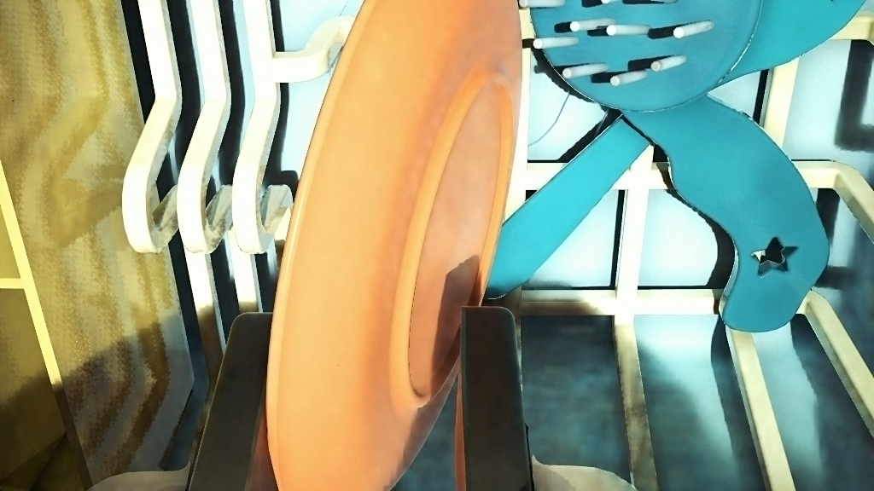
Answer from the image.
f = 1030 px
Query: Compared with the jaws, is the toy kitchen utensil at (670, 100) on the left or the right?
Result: right
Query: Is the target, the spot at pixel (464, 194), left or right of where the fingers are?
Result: right
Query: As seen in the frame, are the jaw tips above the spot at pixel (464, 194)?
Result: no
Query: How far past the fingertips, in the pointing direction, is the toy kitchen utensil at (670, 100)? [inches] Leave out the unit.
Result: 2.0
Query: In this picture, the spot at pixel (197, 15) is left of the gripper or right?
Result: left
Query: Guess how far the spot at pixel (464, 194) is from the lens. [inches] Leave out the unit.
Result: 6.1
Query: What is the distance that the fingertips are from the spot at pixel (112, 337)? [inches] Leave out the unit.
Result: 2.3
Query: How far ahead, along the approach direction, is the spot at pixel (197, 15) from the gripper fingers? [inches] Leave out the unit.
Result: 2.1
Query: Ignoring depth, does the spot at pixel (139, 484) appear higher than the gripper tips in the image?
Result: no
